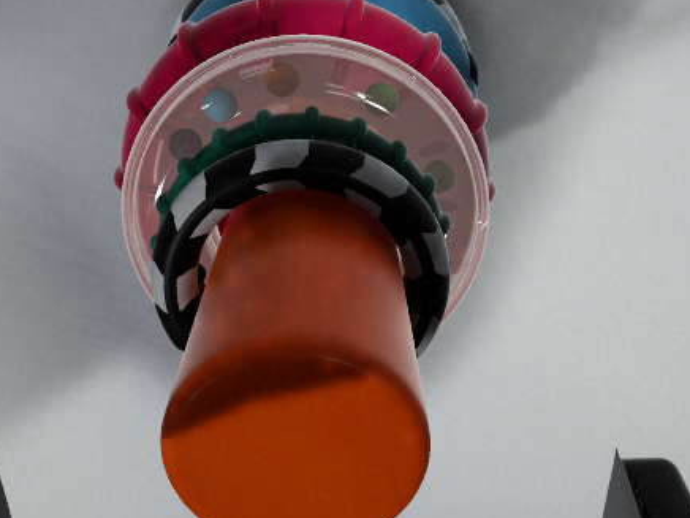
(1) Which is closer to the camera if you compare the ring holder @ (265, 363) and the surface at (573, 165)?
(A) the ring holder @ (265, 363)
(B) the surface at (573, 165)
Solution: A
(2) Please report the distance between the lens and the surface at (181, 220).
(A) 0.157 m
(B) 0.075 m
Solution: A
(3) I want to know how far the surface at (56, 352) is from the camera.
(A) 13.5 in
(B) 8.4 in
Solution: A
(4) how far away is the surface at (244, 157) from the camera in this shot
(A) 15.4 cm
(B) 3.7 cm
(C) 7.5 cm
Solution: A
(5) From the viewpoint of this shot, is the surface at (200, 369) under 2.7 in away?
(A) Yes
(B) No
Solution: B
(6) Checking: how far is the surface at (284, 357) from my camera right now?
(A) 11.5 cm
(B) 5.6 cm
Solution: A
